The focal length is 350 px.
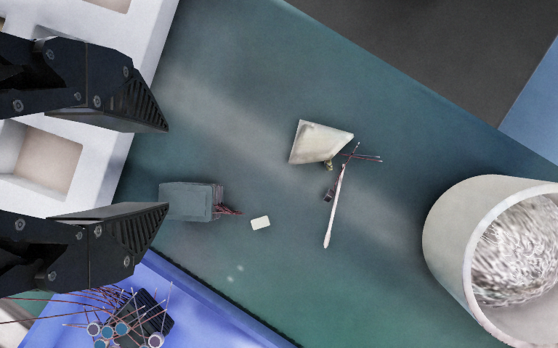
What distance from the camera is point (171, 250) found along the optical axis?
0.261 m

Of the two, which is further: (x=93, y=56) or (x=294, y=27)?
(x=294, y=27)

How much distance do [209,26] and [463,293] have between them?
0.237 meters

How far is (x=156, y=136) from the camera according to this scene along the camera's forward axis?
0.261 meters

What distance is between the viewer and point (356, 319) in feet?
0.829

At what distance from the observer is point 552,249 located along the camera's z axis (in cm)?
20.0

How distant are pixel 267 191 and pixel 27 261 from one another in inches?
6.46

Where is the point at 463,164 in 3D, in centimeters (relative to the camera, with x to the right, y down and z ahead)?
(12.9, -0.6, 24.7)

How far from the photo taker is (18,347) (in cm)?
22.6

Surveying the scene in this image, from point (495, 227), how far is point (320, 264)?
0.113 m

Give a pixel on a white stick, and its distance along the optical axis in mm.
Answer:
(328, 234), 250 mm

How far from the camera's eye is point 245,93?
256mm

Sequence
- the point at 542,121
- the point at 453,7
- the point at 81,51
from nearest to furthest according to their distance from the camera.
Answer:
the point at 81,51
the point at 453,7
the point at 542,121

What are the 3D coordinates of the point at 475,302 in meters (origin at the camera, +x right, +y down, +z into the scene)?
(0.103, 0.068, 0.185)

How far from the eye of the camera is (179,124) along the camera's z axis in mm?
259

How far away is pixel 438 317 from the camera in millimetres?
249

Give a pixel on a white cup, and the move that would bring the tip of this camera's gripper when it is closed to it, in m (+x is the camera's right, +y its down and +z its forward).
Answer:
(472, 204), offset (0.186, 0.021, -0.007)

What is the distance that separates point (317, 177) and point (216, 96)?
9.5 cm

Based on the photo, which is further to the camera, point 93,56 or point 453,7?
point 453,7
